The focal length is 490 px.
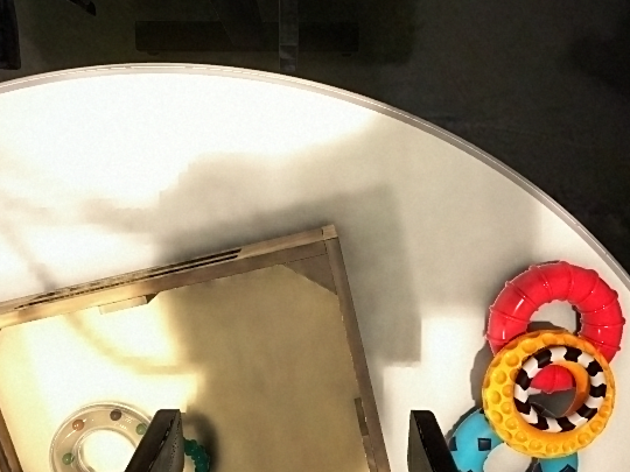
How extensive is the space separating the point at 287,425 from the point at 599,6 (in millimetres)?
1494

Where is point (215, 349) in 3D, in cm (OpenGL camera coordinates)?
(-7.3, -8.3, -35.8)

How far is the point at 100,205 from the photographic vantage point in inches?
13.50

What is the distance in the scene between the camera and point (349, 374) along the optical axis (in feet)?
1.20

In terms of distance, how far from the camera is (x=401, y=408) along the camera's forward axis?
1.229 ft

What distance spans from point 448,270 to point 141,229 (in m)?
0.22

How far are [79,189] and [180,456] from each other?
0.25 meters

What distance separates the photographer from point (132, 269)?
1.151 feet

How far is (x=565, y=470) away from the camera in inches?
13.94

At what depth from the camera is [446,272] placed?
1.176 feet

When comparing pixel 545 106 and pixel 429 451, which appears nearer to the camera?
pixel 429 451

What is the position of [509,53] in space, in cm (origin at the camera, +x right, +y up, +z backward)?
(54.1, 51.0, -137.0)

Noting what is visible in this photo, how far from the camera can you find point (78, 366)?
357 mm

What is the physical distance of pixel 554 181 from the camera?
143.3 centimetres

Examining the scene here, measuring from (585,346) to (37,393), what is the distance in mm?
388

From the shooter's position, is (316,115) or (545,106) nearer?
(316,115)
